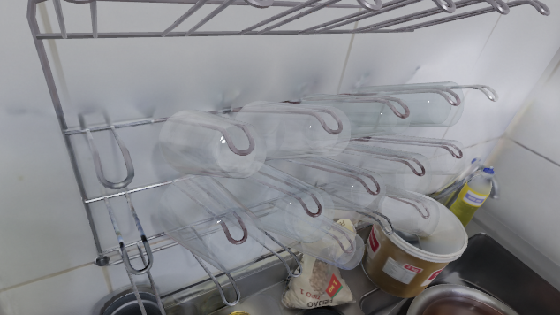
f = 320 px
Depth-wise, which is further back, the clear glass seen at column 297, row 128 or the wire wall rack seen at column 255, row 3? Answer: the clear glass
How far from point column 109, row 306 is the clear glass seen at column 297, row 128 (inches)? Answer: 15.3 in
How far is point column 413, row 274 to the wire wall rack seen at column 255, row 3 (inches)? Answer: 25.8 in
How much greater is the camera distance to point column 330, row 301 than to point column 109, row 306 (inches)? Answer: 8.5 in
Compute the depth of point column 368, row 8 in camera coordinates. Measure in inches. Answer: 7.6 in
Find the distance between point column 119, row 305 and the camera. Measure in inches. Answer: 18.1 in
